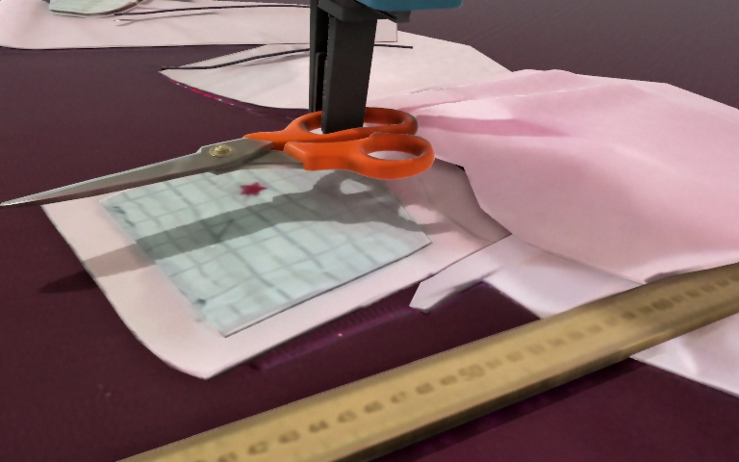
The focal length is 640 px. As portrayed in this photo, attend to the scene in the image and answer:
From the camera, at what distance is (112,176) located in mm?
280

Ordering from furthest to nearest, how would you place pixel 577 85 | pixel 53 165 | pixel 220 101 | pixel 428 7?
pixel 577 85, pixel 220 101, pixel 53 165, pixel 428 7

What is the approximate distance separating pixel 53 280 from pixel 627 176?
28.3 cm

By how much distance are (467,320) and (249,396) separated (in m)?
0.096

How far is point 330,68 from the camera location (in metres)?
0.329

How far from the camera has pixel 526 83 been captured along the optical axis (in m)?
0.470

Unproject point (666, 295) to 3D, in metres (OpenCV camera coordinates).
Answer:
(0.131, 0.029, 0.283)

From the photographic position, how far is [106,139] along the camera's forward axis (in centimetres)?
38.2

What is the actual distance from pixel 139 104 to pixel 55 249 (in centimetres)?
17.2

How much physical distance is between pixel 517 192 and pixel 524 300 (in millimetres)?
81

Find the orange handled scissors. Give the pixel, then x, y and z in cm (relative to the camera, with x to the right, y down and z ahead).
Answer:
[303, 146], at (-3.3, -4.2, 31.6)

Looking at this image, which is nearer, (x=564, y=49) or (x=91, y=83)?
(x=91, y=83)

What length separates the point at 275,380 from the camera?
0.758ft

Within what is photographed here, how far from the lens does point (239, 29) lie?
58.1 cm

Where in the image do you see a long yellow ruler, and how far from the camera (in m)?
(340,422), 0.209 m

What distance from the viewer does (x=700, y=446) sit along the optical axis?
0.728ft

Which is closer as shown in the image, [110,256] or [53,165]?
[110,256]

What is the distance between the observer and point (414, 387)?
224 mm

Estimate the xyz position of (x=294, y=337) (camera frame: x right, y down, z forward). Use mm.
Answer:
(-29, 41, 246)
